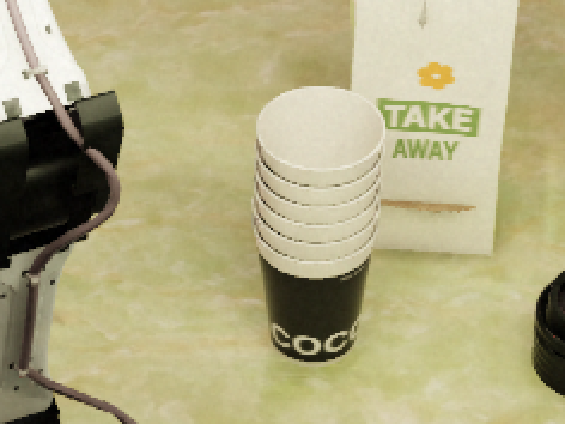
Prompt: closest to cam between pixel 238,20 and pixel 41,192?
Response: Pixel 41,192 is closer.

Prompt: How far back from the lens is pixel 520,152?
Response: Roughly 3.40 m.

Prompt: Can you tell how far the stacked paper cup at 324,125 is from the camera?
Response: About 3.16 m.

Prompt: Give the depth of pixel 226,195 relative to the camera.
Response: Close to 3.36 m.

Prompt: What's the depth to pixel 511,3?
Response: Somewhere near 3.15 m.

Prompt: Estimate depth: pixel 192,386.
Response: 3.20 m, roughly.

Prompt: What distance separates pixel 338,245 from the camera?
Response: I'd say 3.13 m.

